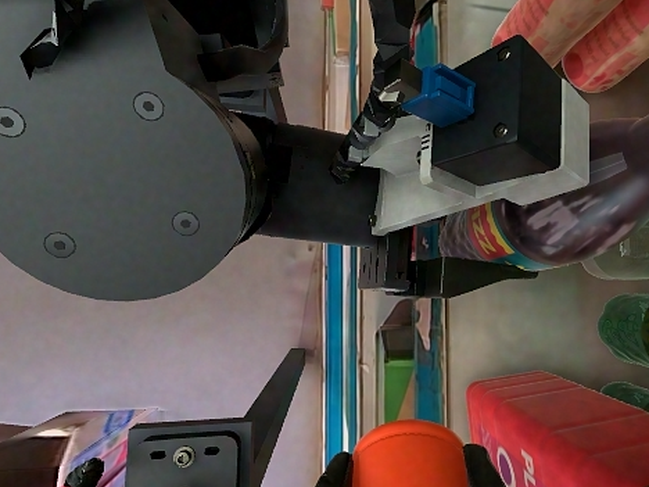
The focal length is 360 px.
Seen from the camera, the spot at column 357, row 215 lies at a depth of 0.169m.
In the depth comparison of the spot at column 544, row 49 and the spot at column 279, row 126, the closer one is the spot at column 279, row 126.
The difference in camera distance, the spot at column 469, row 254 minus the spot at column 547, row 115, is 0.138m.
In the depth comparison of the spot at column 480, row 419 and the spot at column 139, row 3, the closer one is the spot at column 139, row 3.
